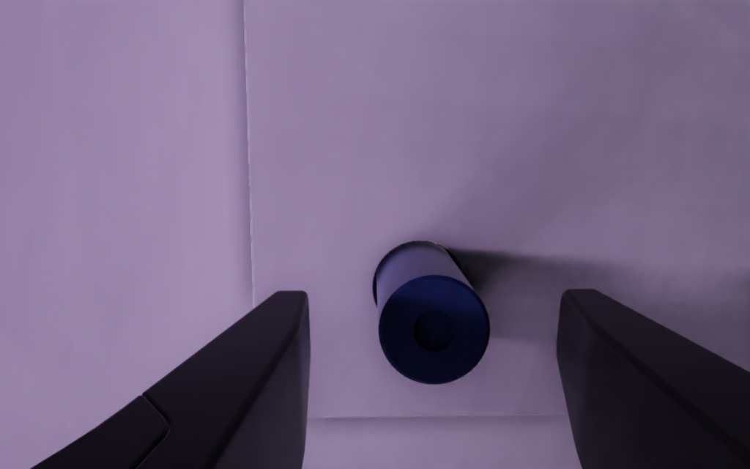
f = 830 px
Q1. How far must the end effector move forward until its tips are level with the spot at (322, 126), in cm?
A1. 4.6 centimetres.

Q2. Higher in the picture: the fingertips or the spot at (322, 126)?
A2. The spot at (322, 126).

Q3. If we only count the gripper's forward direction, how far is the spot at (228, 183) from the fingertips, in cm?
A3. 5.6 centimetres.

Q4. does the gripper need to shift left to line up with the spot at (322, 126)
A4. Yes.

